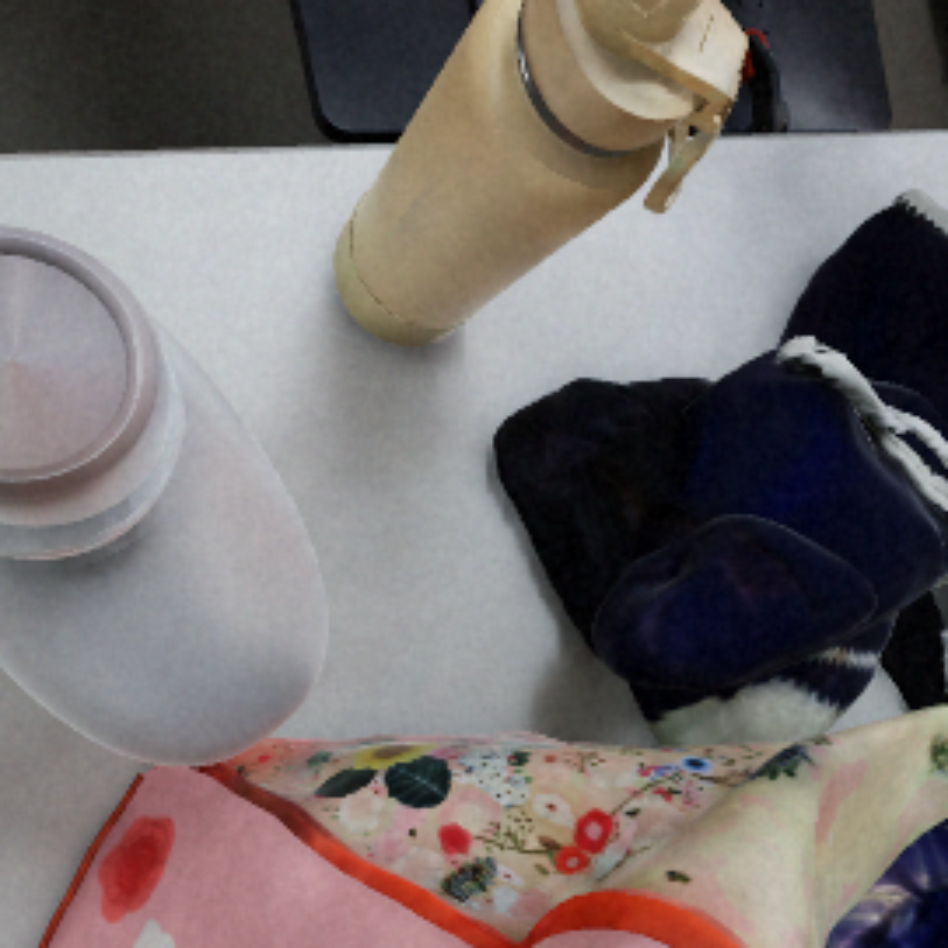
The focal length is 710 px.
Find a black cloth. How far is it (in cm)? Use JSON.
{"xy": [578, 529], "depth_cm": 45.8}
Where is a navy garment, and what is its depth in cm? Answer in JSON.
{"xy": [806, 519], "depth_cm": 40.6}
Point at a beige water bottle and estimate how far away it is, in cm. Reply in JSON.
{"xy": [456, 239], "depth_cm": 31.5}
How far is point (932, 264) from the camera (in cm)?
49.6
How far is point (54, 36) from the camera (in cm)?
123.6
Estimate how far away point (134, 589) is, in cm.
16.5
